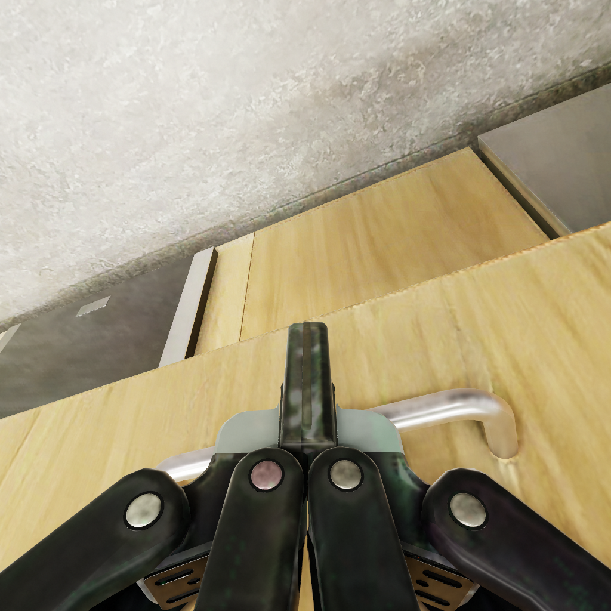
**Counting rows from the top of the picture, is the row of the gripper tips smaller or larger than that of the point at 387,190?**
larger

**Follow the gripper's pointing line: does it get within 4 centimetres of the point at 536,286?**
no

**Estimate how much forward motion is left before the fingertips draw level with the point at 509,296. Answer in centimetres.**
3.7 centimetres

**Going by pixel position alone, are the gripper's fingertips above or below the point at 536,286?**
below

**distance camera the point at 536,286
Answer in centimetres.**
13.8 centimetres

